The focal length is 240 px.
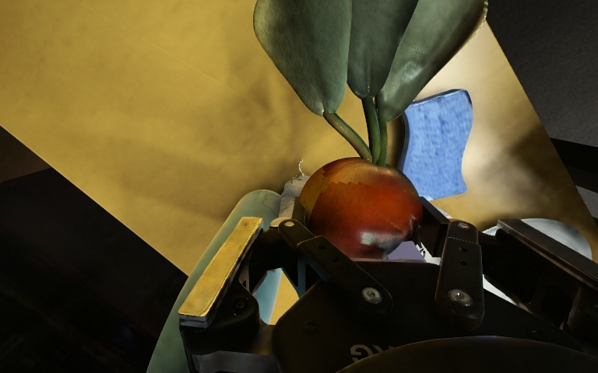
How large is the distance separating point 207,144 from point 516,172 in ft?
1.14

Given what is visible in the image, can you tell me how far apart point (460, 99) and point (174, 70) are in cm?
28.5

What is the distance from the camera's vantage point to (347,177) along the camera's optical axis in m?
0.13

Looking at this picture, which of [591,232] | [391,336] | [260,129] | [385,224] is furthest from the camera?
[591,232]

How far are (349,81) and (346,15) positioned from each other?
36 mm

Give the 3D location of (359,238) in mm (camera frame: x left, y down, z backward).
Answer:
(-31, 27, -124)

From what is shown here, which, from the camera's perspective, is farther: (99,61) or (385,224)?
(99,61)

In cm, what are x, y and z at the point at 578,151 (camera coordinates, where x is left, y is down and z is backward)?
(-53.3, -6.7, -45.4)

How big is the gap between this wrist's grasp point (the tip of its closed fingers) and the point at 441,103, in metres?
0.14

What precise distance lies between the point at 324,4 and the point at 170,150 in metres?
0.24

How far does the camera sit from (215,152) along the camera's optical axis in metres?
0.28

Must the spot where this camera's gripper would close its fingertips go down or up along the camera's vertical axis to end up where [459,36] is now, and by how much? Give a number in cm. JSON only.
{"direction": "up", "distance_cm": 10.3}

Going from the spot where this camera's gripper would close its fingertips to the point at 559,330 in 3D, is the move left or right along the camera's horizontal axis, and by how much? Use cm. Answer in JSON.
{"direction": "right", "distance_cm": 3.2}

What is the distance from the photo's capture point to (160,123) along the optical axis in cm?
27.0

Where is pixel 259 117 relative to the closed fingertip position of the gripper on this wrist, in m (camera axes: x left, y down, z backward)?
(0.083, -0.089, -0.089)

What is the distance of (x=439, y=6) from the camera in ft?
0.44

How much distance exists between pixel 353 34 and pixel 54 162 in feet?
1.23

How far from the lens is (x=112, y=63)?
24.9cm

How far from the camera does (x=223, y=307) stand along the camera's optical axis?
0.07 meters

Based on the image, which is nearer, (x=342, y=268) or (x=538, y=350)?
(x=538, y=350)

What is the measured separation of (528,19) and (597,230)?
92.0 cm

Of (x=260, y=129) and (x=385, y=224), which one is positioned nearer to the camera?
(x=385, y=224)

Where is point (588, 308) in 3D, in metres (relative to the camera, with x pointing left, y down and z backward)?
(-0.084, 0.036, -0.070)

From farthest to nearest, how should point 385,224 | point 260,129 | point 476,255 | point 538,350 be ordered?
point 260,129 > point 385,224 > point 476,255 > point 538,350

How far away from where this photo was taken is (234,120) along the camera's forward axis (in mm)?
263

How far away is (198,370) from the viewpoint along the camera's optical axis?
2.82 inches

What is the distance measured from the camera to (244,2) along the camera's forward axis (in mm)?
223
